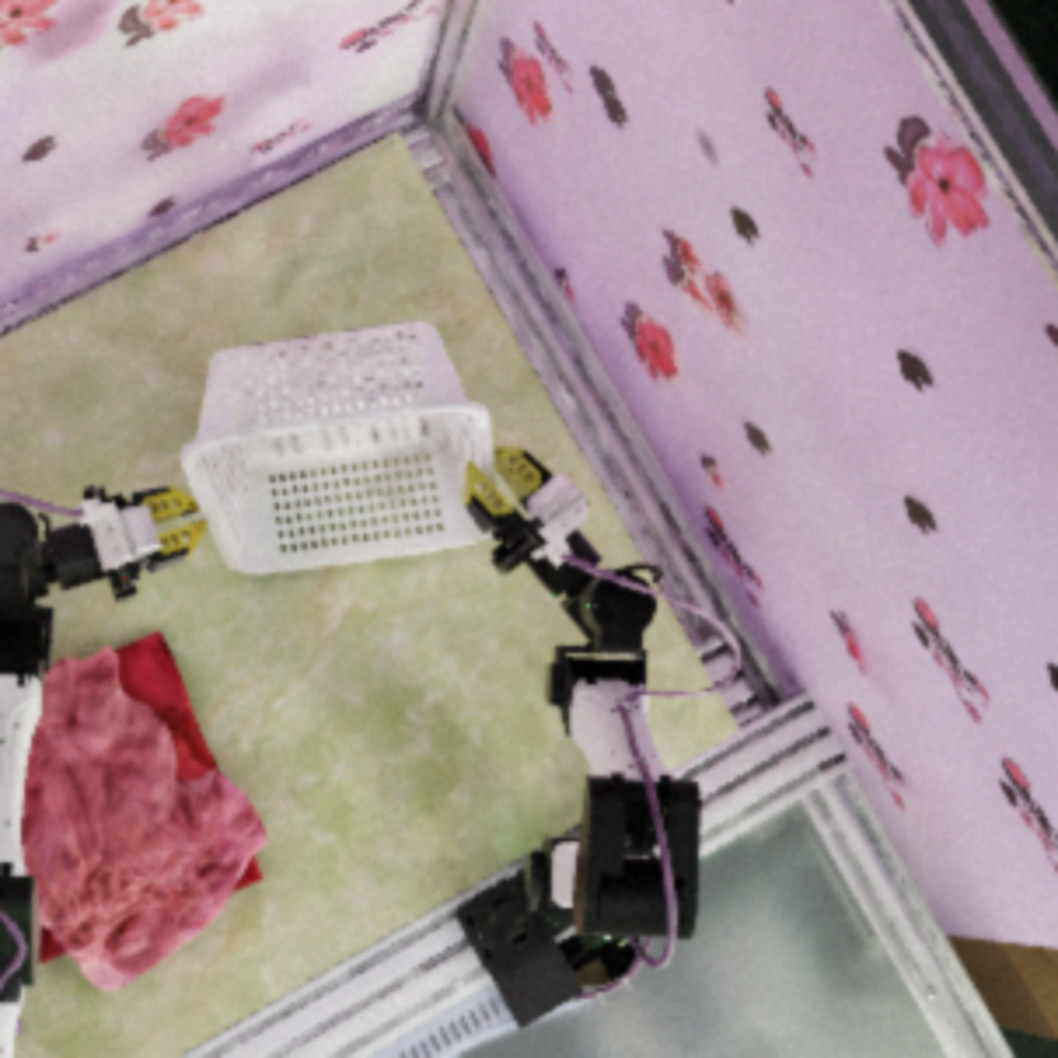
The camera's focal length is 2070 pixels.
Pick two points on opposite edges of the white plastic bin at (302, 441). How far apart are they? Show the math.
Real size ≈ 26.8 cm
Edges: (181, 470), (492, 426)
Size in pixels = sqrt((492 - 181)^2 + (470 - 426)^2) = 314 px
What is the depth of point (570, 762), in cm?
204.8
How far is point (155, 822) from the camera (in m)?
1.934
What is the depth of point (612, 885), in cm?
161.8
